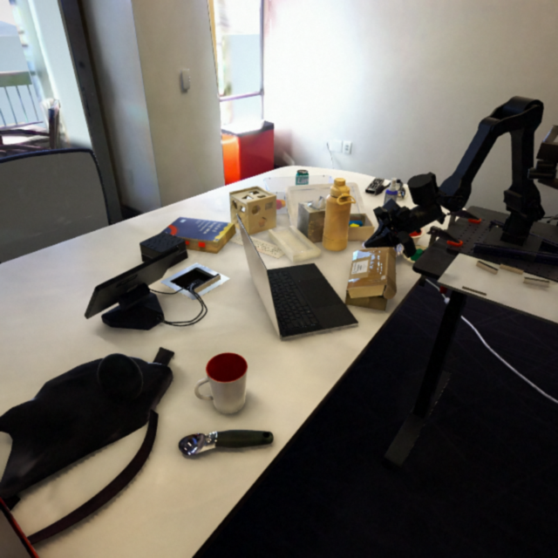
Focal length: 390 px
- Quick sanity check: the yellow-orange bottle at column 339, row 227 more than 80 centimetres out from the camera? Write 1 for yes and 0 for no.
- 1
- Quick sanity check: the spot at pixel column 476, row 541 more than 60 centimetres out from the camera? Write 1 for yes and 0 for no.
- 1
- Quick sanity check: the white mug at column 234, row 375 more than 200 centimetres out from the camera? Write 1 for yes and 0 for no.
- 0
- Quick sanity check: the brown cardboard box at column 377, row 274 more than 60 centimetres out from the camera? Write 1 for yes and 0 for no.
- 1
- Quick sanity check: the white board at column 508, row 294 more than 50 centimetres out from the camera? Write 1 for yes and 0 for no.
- 1
